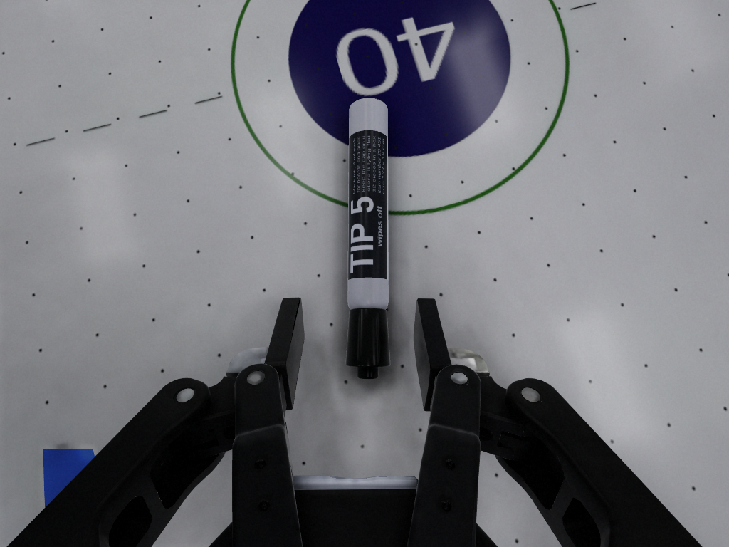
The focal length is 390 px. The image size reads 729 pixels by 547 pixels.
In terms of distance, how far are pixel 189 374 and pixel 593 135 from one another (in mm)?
217

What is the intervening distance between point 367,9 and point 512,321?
172 mm

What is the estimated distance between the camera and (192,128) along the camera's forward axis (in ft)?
0.62

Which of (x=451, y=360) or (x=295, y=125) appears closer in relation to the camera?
(x=451, y=360)

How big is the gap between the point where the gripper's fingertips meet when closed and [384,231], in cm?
3.7

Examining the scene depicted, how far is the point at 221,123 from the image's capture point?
189mm

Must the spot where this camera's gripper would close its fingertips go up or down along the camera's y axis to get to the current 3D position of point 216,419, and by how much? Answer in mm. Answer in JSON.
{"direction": "down", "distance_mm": 24}

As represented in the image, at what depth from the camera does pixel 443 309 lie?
17.3 cm

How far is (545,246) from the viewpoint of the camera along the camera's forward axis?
0.18 m

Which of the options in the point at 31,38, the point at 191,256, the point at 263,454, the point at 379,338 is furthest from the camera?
the point at 31,38

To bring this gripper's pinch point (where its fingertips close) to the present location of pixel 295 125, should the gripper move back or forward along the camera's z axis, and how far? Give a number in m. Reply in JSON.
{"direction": "forward", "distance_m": 0.032}

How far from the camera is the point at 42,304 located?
175mm

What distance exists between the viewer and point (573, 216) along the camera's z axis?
179 mm

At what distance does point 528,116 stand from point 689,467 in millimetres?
168

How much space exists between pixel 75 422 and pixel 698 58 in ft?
1.11

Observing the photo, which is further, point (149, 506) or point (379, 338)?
point (379, 338)

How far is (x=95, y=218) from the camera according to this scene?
0.18 metres

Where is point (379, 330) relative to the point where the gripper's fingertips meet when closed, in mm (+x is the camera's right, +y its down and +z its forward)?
(8, 6, -2)

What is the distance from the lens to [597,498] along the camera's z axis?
8.2cm

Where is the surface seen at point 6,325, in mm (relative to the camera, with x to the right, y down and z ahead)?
(-161, 23, 174)

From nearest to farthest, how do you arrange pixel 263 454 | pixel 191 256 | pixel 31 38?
pixel 263 454
pixel 191 256
pixel 31 38

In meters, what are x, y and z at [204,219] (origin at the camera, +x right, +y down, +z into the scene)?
(-0.075, -0.025, 0.181)

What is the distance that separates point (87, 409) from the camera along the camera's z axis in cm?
16.7

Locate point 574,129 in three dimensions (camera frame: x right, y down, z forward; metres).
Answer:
(0.101, -0.069, 0.187)

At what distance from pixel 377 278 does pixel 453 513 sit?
3.74 inches

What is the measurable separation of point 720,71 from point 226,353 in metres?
0.27
